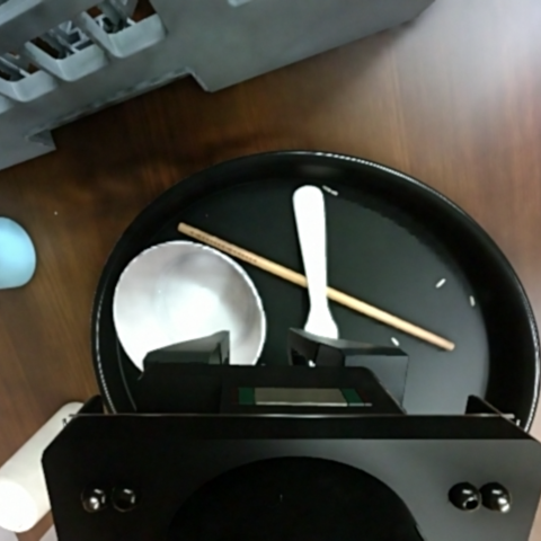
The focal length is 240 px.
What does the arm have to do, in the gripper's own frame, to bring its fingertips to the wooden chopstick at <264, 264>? 0.6 cm right, then 4.1 cm up, then 5.8 cm forward.
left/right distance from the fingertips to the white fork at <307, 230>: 3.8 cm right.
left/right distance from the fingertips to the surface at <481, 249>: 14.4 cm right.
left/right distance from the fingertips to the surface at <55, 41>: 15.6 cm left.
